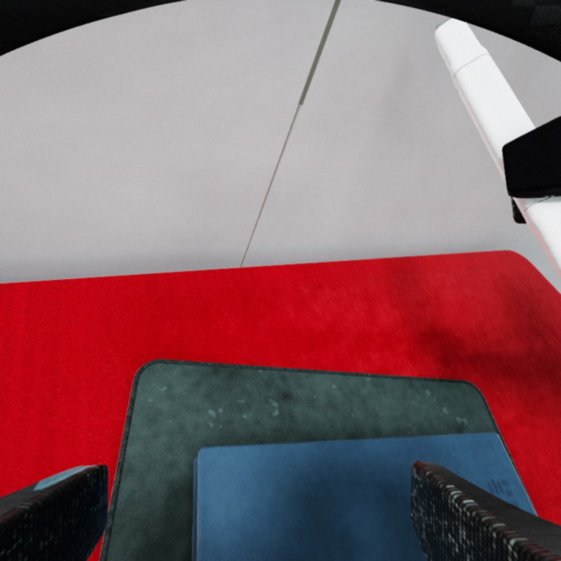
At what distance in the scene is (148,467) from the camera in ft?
0.629

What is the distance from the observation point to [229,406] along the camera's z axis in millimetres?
226

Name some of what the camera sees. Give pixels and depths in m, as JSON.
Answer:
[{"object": "white pen", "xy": [480, 78], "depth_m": 0.154}]

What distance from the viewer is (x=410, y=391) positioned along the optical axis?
0.279 metres

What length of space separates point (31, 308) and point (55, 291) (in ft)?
0.059

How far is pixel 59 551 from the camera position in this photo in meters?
0.089

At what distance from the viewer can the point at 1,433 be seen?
18.3cm

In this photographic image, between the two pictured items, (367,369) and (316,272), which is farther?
(316,272)

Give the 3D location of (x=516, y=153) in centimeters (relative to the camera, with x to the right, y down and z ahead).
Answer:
(8.7, -4.7, 13.0)

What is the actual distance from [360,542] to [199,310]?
17.3 centimetres

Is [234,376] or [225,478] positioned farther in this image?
[234,376]

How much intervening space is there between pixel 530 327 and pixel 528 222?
1.049 feet

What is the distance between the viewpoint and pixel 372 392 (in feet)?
0.876

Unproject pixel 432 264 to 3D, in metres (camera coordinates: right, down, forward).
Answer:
(0.172, -0.019, 0.403)

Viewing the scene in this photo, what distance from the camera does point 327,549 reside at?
0.177 m

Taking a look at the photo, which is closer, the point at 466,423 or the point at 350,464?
the point at 350,464

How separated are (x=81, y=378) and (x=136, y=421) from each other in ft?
0.140

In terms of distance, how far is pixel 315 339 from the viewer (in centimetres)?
28.4
